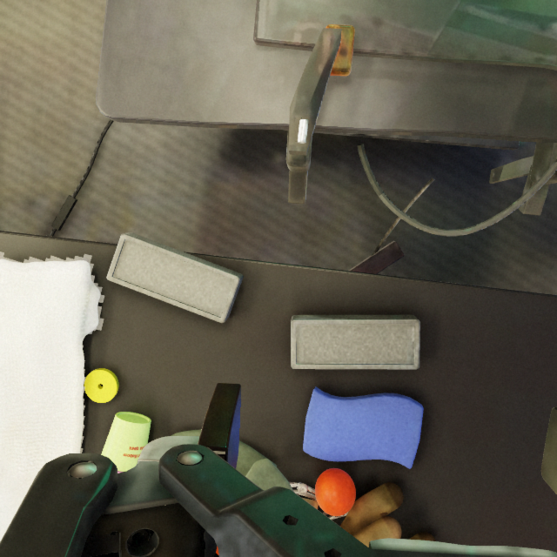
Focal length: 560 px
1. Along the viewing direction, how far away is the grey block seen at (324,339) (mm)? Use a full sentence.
Relative to the camera, the grey block seen at (324,339) sits at a depth of 554 mm.
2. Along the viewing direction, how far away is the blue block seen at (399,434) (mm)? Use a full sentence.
Relative to the camera, the blue block seen at (399,434) sits at a depth of 569 mm.
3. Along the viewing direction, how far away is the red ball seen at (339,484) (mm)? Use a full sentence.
Relative to the camera, the red ball seen at (339,484) sits at a depth of 553 mm.
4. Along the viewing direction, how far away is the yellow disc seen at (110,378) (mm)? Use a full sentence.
Relative to the camera, the yellow disc seen at (110,378) sits at a depth of 589 mm.
